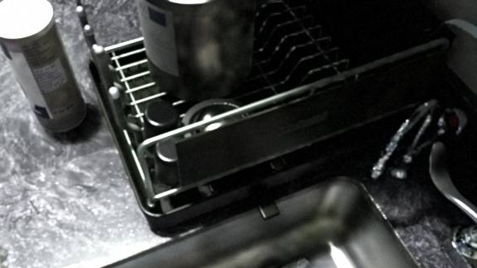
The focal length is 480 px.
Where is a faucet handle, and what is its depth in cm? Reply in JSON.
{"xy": [440, 156], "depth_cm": 56.2}
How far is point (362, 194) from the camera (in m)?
0.66
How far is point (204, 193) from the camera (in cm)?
63.9
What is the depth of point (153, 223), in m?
0.61
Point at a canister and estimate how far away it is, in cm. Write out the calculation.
Position in the image: (62, 95)
Opposite edges: (21, 88), (72, 69)
Size in the image = sqrt((72 - 21)**2 + (88 - 69)**2) = 54 px
Physical size ~ 7.1 cm
Depth = focal length * physical size / size in the image = 480 * 7.1 / 54 = 63.1 cm
